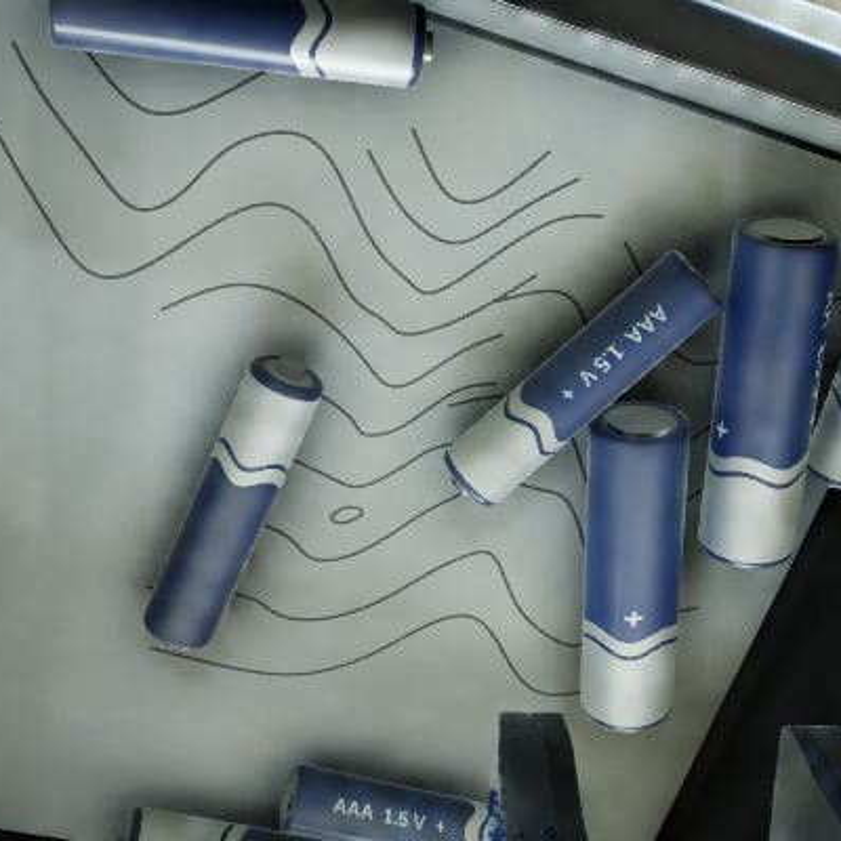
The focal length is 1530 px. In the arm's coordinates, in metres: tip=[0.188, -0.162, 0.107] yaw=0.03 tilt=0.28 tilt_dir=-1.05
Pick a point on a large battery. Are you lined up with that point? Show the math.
Large battery: at (648, 608)
Spot straight below the gripper: (547, 514)
Offset right in the image ≈ 0.013 m
Offset up in the image ≈ -0.007 m
Image right, in the arm's axes = (cos(yaw), sin(yaw)) = (cos(0.03), sin(0.03)) = (1.000, 0.030)
Image up, in the arm's axes = (-sin(yaw), cos(yaw)) = (-0.030, 1.000)
Move = offset right × image right + offset up × image up = 0.013 × (1.000, 0.030) + (-0.007) × (-0.030, 1.000) = (0.013, -0.007) m
Target = tip + move = (0.188, -0.162) + (0.013, -0.007) = (0.201, -0.169) m
Distance to move = √(0.013² + (-0.007)²) = 0.015 m
Lined up (within 0.02 m)? 0.015 < 0.02, so yes
